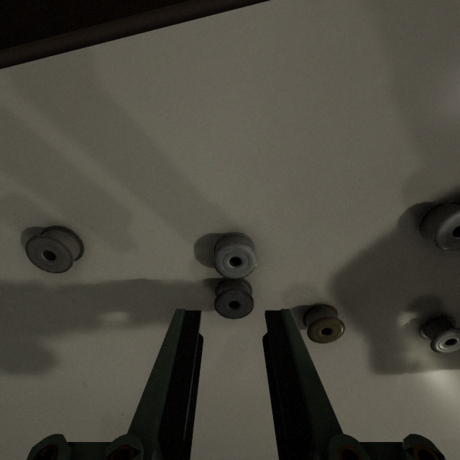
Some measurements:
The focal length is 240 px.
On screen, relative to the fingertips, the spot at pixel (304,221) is higher.
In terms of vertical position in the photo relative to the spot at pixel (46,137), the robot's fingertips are further down.
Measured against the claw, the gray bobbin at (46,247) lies left.
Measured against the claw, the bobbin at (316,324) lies right.
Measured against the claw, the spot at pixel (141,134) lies left.
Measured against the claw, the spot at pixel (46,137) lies left.
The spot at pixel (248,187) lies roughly 6.8 centimeters from the fingertips.
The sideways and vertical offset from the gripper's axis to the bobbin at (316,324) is 4.8 centimeters right and 1.6 centimeters down.
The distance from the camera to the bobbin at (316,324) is 13.9 centimeters.
